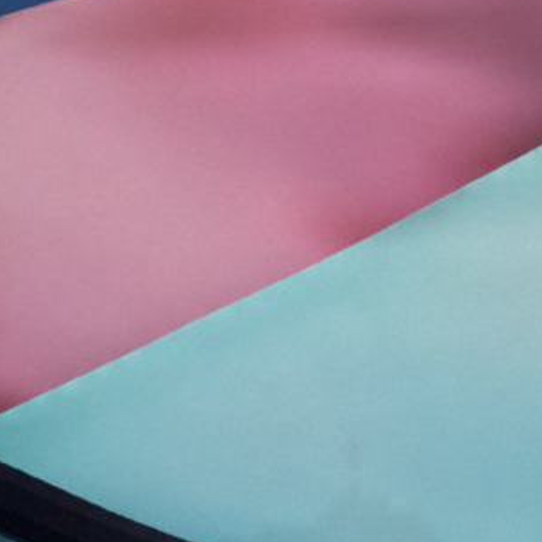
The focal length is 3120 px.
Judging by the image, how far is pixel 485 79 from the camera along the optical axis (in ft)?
1.39

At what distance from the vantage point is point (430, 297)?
14.46 inches

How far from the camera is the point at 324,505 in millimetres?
344

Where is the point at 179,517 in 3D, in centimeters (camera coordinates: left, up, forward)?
(1.0, -2.7, 34.4)

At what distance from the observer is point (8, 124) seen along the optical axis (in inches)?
16.51

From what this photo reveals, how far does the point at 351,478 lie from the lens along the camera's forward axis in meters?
0.35

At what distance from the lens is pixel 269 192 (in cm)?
40.8

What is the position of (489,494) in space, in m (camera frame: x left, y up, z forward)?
(-0.024, -0.025, 0.344)

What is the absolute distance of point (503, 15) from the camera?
43.2 cm

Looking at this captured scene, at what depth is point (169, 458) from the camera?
350 mm

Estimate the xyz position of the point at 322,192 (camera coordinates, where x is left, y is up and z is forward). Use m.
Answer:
(-0.007, 0.010, 0.407)

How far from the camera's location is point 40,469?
349 mm
